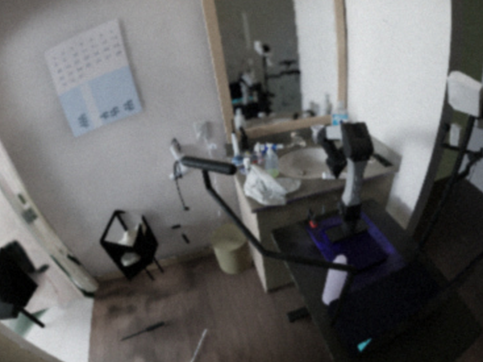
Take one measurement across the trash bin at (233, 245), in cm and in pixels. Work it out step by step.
Actual size ≈ 38.2 cm
Edges: (223, 225), (241, 272)
Apparent size = sqrt((241 - 223)^2 + (272 - 225)^2) = 50 px
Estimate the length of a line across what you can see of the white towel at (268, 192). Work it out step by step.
Actual size ≈ 12.8 cm
Edges: (265, 205), (274, 177)
Apparent size = sqrt((274 - 265)^2 + (205 - 177)^2) = 29 px
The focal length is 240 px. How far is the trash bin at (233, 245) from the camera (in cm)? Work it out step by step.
Distance from the camera = focal length * actual size / apparent size = 240 * 38.2 / 50 = 183.4 cm
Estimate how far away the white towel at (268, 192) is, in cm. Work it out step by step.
Distance from the camera = focal length * actual size / apparent size = 240 * 12.8 / 29 = 105.9 cm
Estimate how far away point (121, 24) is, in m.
0.859
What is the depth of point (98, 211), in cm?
149.3
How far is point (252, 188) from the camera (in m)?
1.137
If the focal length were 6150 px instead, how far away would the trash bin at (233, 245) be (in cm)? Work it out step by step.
Distance from the camera = focal length * actual size / apparent size = 6150 * 38.2 / 50 = 4698.6 cm
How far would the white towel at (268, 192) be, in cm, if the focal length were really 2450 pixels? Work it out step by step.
Distance from the camera = focal length * actual size / apparent size = 2450 * 12.8 / 29 = 1081.4 cm
